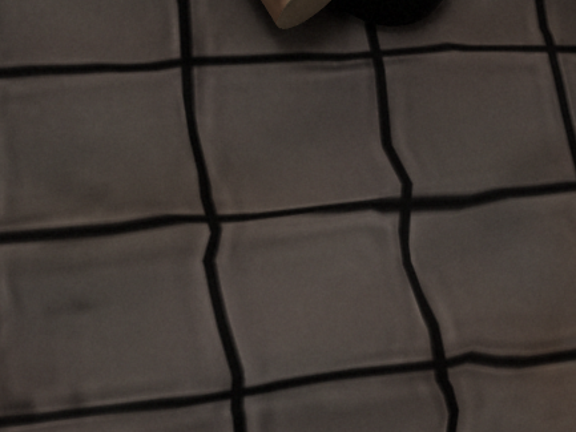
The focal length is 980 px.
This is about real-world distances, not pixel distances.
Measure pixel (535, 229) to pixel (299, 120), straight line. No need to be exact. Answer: 6 centimetres
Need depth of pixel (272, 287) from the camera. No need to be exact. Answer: 21 centimetres
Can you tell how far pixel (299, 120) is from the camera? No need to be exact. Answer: 23 centimetres
